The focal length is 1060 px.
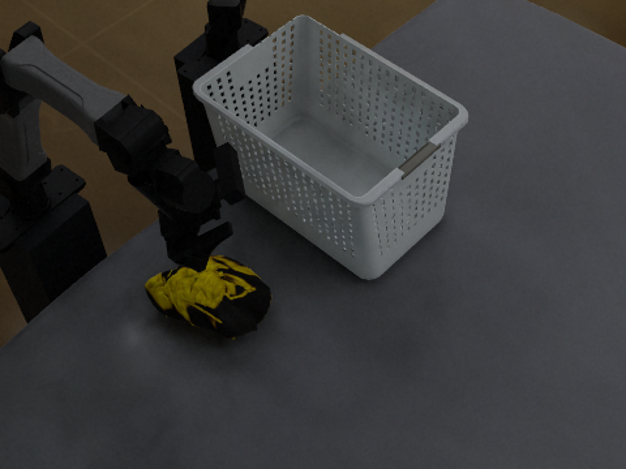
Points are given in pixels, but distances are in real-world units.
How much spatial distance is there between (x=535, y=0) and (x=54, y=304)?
1.82 m

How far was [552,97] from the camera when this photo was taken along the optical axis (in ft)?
6.52

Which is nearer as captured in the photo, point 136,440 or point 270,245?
point 136,440

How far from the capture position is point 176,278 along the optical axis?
65.55 inches

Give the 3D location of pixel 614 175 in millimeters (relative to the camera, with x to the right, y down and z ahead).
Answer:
(535, -105, 1861)

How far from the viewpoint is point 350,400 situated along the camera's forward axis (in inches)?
63.40

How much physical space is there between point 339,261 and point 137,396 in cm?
39.2

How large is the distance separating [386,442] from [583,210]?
560mm

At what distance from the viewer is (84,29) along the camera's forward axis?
3015 mm

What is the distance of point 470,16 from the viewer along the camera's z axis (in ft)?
7.01

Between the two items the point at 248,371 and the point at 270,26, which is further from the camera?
the point at 270,26

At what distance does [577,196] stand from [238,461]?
2.464 feet

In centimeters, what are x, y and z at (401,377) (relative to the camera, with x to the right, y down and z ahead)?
(13.6, 22.0, 163.1)

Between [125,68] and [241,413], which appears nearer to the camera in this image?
[241,413]

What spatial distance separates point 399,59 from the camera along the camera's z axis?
2.07 meters

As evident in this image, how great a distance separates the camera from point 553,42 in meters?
2.08

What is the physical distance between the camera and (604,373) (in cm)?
161.7
